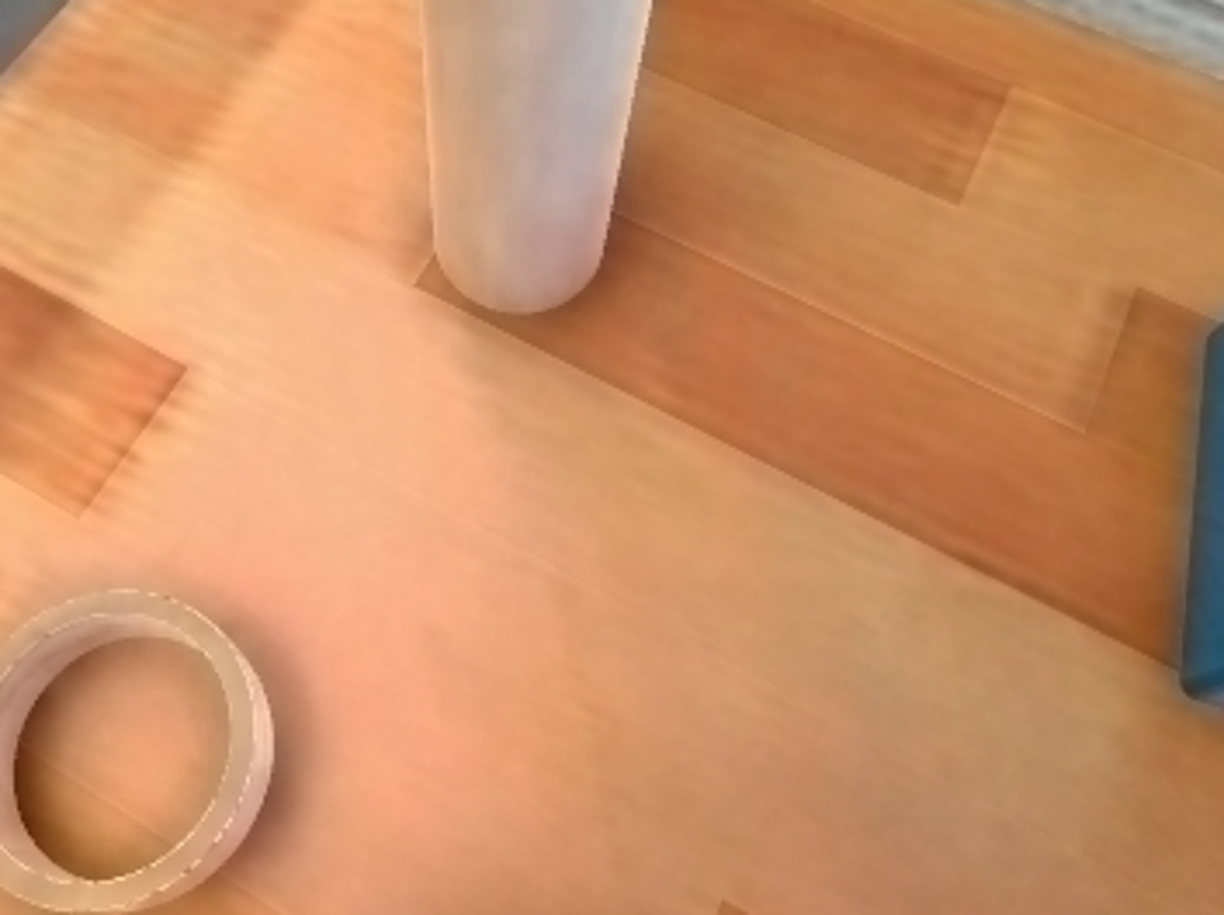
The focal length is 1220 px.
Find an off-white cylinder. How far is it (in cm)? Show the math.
Location: (546, 74)
Opposite edges: (420, 24), (648, 24)
Span in the image = 648 - 420 = 228 px
True span ~ 2.8 cm
Distance from the camera = focal length * true span / span in the image = 1220 * 2.8 / 228 = 15.0 cm
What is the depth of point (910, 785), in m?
0.171
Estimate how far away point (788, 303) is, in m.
0.204
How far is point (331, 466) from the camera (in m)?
0.191
